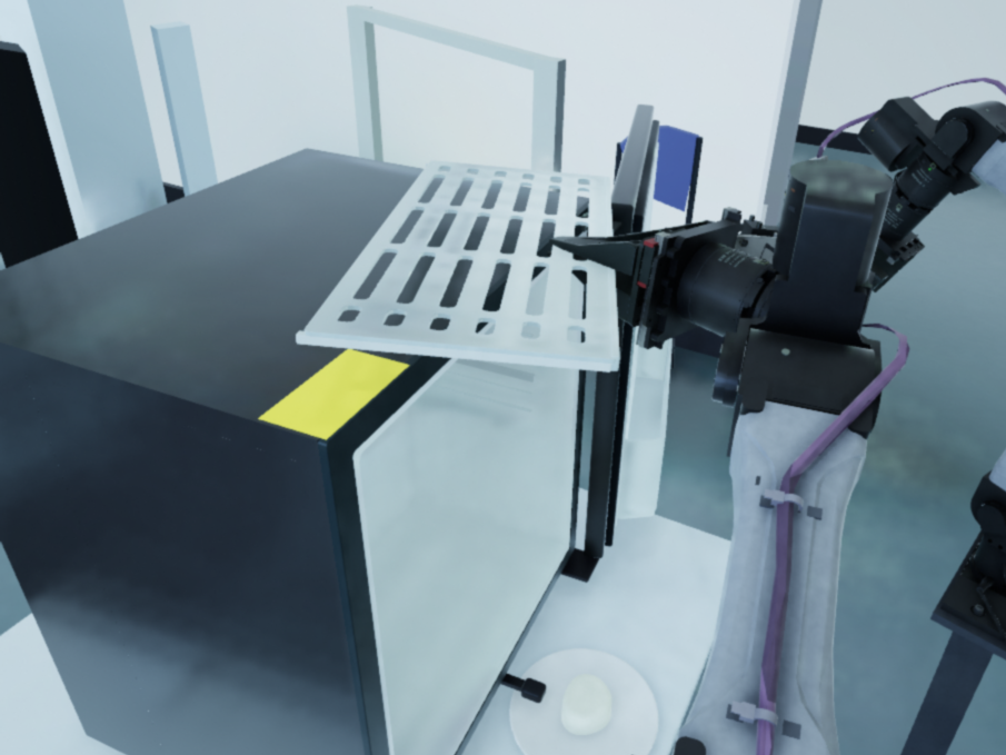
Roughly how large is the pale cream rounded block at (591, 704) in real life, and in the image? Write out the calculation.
True size ≈ 5.1 cm
Edges: (562, 704), (611, 704)
Size in pixels = 611 − 562 = 49 px
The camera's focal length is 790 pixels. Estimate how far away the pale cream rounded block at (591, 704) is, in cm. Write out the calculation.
Distance = focal length × true size ÷ size in pixels = 790 × 5.1 ÷ 49 = 82.2 cm
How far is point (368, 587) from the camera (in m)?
0.509
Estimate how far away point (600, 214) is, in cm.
63.8
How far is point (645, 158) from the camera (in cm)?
94.1
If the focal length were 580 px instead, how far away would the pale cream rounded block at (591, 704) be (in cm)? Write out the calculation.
Distance = focal length × true size ÷ size in pixels = 580 × 5.1 ÷ 49 = 60.4 cm
